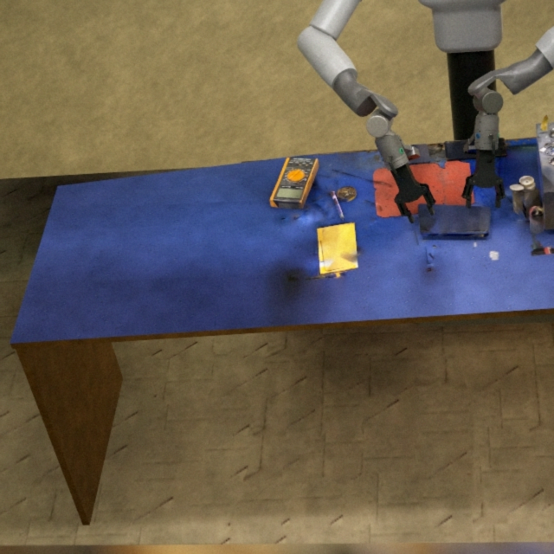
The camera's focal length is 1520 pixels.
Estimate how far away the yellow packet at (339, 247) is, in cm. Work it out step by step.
Physical span ≈ 9.7 cm
Endpoints: (318, 249), (356, 246)
Apparent span = √((356 − 318)² + (249 − 246)²) = 38 px
Distance from the camera = focal length × physical span / apparent span = 1520 × 9.7 / 38 = 388.0 cm
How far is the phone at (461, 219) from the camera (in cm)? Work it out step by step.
Physical span ≈ 17.8 cm
Endpoints: (419, 219), (489, 220)
Apparent span = √((489 − 419)² + (220 − 219)²) = 70 px
Distance from the camera = focal length × physical span / apparent span = 1520 × 17.8 / 70 = 386.5 cm
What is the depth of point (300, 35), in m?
3.921
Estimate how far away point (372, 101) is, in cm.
377.2
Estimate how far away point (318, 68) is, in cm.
386.6
